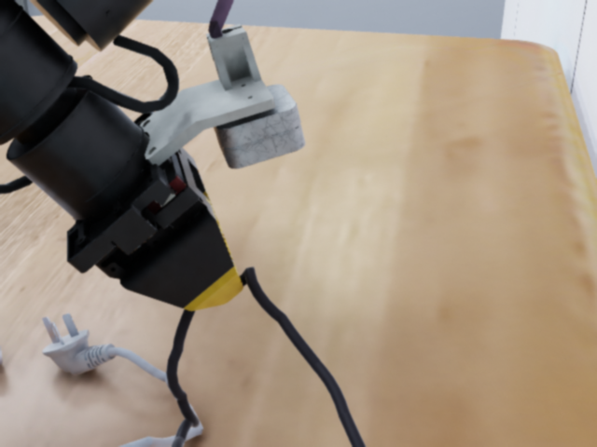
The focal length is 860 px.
### Does the camera see the black cord seen at 349,425 from a shorter distance than the white cord seen at 66,358?
Yes

### Compared with point 218,196, is point 502,416 farther from the camera?
No

### depth of point 493,162
Use centimeters. Roughly is fine. Digits only.
97

### How far do you reckon the white cord seen at 66,358 is from the black cord seen at 349,425? Use centimeters. Roughly is fine. Digits only.
27

### Quick one: point 549,179 or point 79,136, which is farther out from the camera?
point 549,179

### So is point 354,223 further from the camera than 40 centimetres, would you say?
Yes

### From the camera, how far is point 9,34? Use centimeters. Roughly is fine. Digits only.
39

